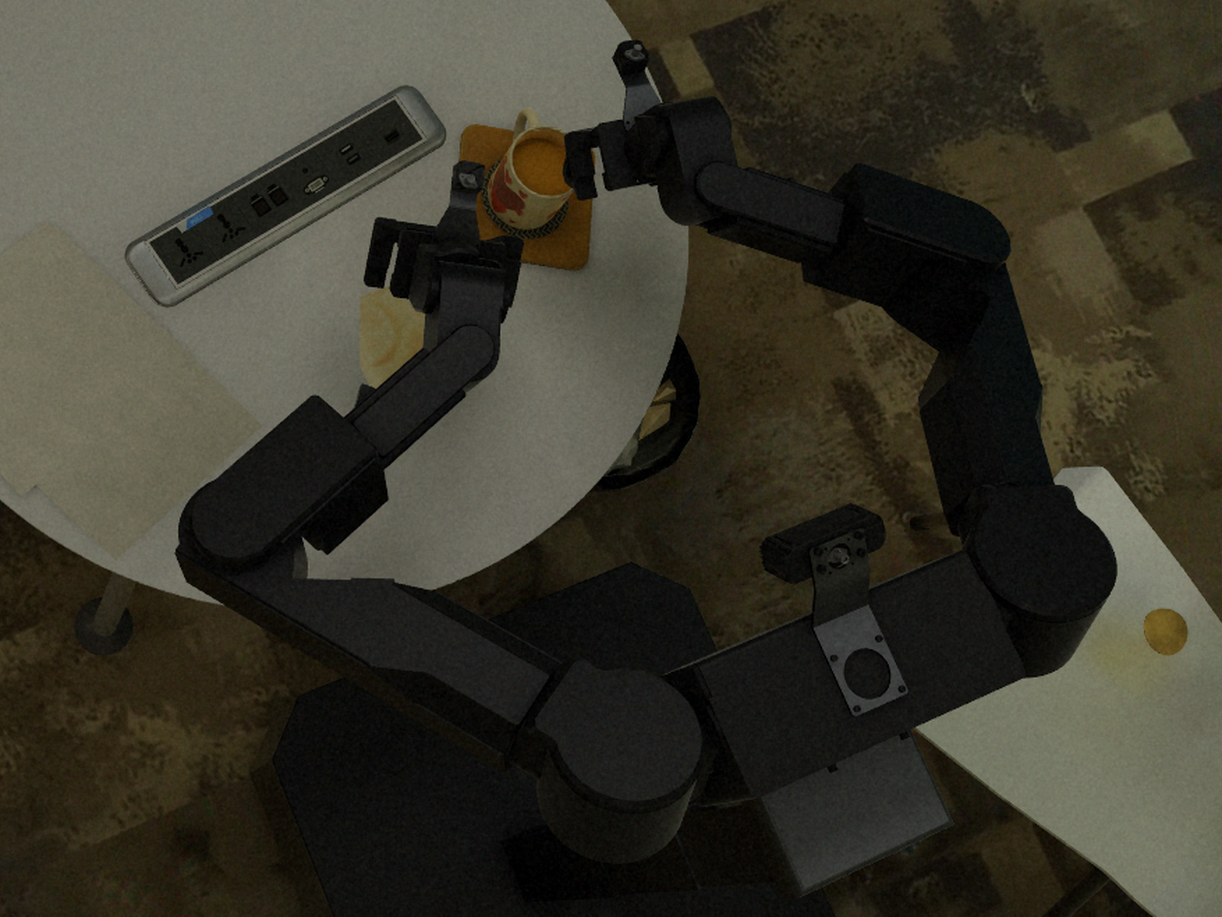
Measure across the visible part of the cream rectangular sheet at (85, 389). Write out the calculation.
Physical span ≈ 18.3 cm
Opposite edges: (30, 447), (153, 320)
Span in pixels = sqrt((153 - 30)^2 + (447 - 320)^2) = 177 px
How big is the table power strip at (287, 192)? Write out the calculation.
Physical span ≈ 38.1 cm
Opposite edges: (139, 282), (431, 107)
Span in pixels = sqrt((431 - 139)^2 + (282 - 107)^2) = 340 px
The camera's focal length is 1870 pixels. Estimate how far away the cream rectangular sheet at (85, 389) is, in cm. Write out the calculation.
Distance from the camera = focal length * physical span / span in pixels = 1870 * 18.3 / 177 = 193.3 cm
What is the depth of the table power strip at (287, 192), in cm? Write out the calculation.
Distance from the camera = focal length * physical span / span in pixels = 1870 * 38.1 / 340 = 209.6 cm
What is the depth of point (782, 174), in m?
2.949
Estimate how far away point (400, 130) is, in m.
2.035
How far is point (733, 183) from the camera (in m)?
1.709
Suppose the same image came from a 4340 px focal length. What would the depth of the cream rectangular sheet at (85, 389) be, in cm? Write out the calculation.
Distance from the camera = focal length * physical span / span in pixels = 4340 * 18.3 / 177 = 448.7 cm
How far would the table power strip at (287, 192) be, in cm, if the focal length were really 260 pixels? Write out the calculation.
Distance from the camera = focal length * physical span / span in pixels = 260 * 38.1 / 340 = 29.1 cm
